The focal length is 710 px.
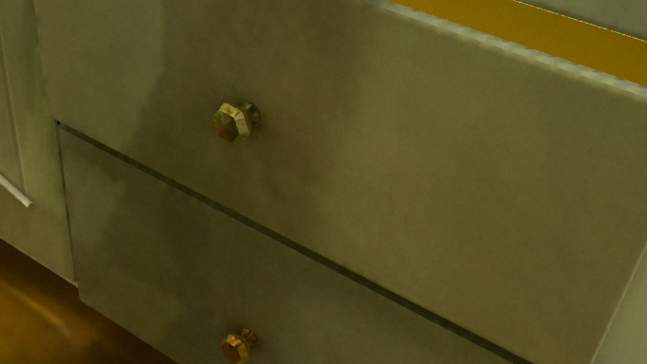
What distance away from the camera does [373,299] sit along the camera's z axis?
535 millimetres

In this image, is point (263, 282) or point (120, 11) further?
point (263, 282)

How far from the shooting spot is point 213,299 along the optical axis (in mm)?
652

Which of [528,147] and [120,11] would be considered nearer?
[528,147]

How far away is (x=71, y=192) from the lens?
0.715 metres

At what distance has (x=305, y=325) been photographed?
1.946 feet

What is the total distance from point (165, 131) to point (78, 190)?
0.574 feet

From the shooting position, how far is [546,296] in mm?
437

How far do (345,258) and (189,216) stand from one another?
0.550ft

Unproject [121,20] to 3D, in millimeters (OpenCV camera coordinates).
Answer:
(-154, -123, 557)

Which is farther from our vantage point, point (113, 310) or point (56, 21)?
point (113, 310)

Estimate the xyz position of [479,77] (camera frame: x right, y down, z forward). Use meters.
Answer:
(0.089, -0.060, 0.404)

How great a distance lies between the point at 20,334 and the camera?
88.5cm

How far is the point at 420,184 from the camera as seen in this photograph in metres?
0.458

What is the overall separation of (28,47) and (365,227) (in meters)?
0.388

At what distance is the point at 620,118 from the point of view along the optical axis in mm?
367

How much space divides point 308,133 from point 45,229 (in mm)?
445

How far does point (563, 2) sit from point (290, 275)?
310 millimetres

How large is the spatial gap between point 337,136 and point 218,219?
16.7cm

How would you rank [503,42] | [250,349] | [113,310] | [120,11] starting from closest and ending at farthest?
1. [503,42]
2. [120,11]
3. [250,349]
4. [113,310]

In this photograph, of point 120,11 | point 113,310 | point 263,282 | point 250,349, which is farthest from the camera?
point 113,310

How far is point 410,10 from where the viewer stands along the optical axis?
1.379ft

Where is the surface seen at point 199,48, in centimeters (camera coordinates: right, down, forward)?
(-8.9, -9.6, 52.2)
